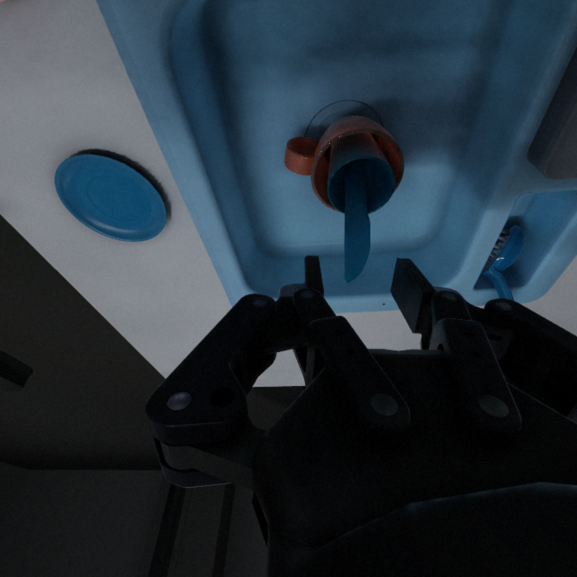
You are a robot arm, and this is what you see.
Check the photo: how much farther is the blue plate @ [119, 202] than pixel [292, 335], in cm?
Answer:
Depth difference is 19.2 cm.
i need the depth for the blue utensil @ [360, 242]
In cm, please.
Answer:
19.5 cm, roughly.
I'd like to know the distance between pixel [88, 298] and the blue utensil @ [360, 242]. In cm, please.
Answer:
Close to 41.1 cm.
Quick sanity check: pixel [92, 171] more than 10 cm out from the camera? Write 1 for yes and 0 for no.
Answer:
1
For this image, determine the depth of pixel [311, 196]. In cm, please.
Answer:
That's 25.8 cm.
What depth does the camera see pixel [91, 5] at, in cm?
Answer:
I'd say 19.9 cm.
